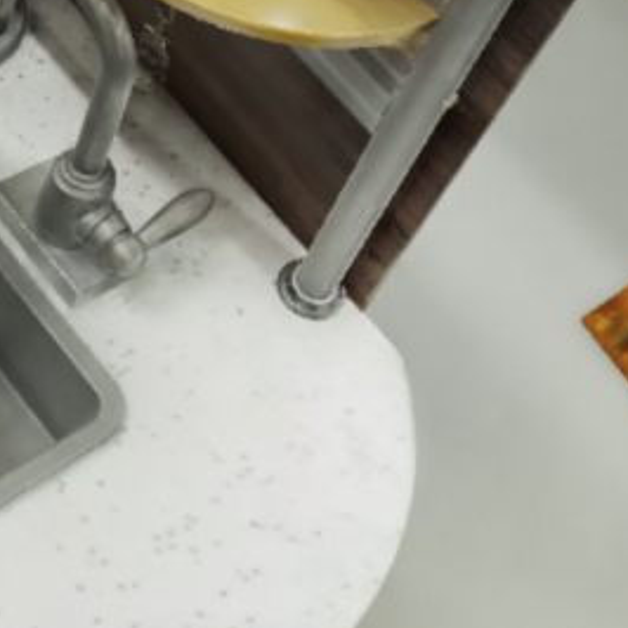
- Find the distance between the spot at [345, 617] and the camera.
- Approximately 75.2 cm
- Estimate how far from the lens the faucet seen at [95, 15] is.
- Approximately 67.5 cm
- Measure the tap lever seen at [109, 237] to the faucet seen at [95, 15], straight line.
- Approximately 14.4 cm
